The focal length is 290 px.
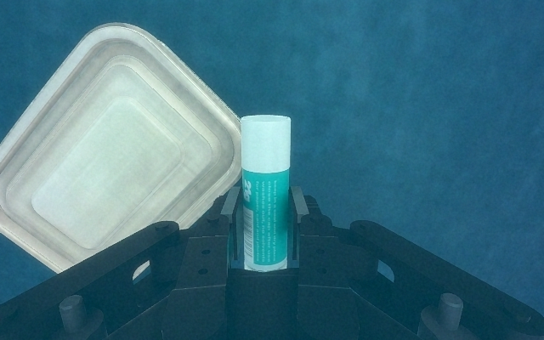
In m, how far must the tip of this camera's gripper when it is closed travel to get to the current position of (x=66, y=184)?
0.14

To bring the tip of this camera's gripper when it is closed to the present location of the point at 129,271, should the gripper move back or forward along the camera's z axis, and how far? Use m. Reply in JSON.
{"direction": "back", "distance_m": 0.064}

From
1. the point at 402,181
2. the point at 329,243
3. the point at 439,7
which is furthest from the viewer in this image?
the point at 402,181

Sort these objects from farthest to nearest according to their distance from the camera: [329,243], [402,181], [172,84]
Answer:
[402,181], [172,84], [329,243]

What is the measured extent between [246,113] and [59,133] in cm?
13.4

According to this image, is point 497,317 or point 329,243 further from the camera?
point 329,243

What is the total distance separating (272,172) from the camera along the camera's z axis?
0.14 meters

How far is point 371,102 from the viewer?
0.819ft

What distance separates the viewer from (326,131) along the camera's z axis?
0.26 metres

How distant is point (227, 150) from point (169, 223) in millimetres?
91

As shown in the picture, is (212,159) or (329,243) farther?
(212,159)

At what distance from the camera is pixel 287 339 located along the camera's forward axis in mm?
61

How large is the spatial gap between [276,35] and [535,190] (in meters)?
0.28

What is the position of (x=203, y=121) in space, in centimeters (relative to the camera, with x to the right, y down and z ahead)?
(-4.4, -3.2, 18.9)

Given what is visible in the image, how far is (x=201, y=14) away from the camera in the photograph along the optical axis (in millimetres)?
229

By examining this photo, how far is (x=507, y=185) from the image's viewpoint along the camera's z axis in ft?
0.90

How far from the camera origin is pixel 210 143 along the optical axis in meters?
0.19

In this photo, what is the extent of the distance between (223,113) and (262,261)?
0.09 m

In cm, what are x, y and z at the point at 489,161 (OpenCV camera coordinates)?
(19.8, -0.7, 26.6)

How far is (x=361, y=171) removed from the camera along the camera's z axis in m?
0.27

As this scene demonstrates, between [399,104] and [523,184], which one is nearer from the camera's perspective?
[399,104]

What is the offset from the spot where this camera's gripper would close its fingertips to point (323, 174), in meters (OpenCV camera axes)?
(0.051, -0.016, 0.116)

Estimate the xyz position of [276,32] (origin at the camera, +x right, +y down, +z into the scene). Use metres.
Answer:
(0.004, -0.110, 0.233)

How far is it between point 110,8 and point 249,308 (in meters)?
0.25

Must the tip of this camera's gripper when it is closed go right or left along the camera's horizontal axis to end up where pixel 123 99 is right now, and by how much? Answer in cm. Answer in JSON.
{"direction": "left", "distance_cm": 8.6}

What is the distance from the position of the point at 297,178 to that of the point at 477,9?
19.6 cm

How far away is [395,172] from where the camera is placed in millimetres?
269
